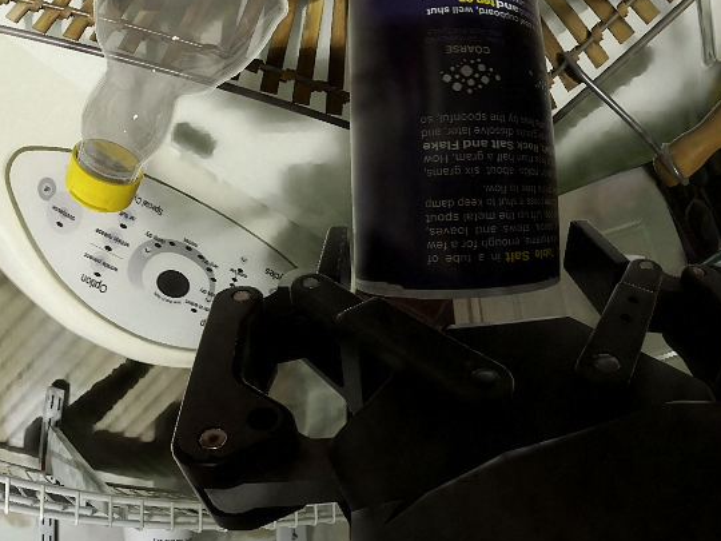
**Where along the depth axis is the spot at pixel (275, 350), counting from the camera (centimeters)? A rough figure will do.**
12

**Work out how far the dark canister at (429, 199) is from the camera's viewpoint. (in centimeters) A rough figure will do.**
14

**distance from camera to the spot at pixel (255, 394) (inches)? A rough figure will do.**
3

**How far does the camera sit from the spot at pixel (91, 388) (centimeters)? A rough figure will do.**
53

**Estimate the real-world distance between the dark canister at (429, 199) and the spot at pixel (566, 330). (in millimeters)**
61

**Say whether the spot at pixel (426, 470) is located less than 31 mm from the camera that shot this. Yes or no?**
no

